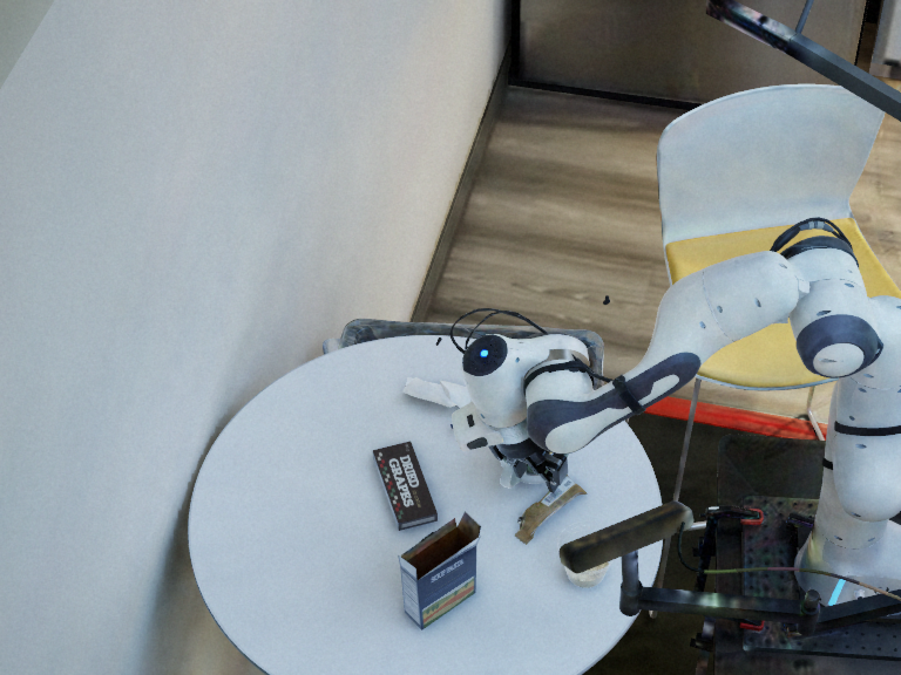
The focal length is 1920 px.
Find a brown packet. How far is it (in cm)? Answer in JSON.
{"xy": [527, 533], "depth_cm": 302.5}
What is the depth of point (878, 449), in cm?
277.5
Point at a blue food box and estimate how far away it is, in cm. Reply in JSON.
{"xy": [434, 560], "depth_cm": 290.5}
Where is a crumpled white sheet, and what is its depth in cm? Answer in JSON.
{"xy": [453, 396], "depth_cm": 320.2}
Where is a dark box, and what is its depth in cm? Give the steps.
Location: (406, 495)
Edge pixels: (384, 492), (424, 478)
Span in pixels = √((424 - 384)² + (492 - 478)²) = 42 px
True span ≈ 6.8 cm
Distance = focal length × true span / span in pixels = 1920 × 6.8 / 42 = 310.9 cm
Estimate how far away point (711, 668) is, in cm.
408.3
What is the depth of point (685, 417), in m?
4.54
